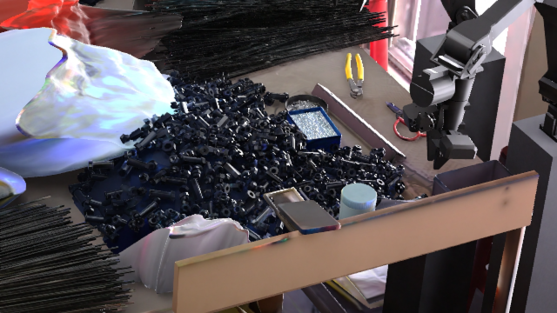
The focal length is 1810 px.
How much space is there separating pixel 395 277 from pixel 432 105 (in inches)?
40.19

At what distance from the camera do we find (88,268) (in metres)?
3.013

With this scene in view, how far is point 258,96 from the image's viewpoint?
3.686 m

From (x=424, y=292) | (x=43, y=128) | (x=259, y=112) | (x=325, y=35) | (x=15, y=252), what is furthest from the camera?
(x=424, y=292)

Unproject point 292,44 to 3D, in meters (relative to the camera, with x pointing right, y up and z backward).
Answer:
(0.031, 0.239, -3.875)

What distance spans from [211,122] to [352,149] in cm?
30.0

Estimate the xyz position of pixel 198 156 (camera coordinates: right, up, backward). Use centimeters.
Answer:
(-14.7, 0.1, -334.5)

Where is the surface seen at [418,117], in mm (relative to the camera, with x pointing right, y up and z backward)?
(253, 70, -3290)

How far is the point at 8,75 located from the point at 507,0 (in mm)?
941

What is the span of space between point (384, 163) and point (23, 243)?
30.03 inches

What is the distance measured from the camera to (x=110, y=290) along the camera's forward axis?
302.7 cm

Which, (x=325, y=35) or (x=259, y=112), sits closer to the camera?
(x=259, y=112)

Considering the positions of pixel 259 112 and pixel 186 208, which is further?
pixel 259 112

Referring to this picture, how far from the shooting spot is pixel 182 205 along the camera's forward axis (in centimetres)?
324.9

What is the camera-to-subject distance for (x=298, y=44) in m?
3.870

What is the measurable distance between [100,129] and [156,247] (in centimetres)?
32.2

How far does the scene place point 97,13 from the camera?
3787mm

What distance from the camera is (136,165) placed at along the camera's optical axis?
329.7 cm

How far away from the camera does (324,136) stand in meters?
3.524

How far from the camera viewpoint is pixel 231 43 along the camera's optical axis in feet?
12.460

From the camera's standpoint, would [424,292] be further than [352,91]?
Yes

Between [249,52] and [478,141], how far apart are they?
565 mm

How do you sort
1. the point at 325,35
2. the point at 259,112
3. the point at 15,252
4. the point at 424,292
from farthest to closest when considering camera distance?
the point at 424,292 → the point at 325,35 → the point at 259,112 → the point at 15,252
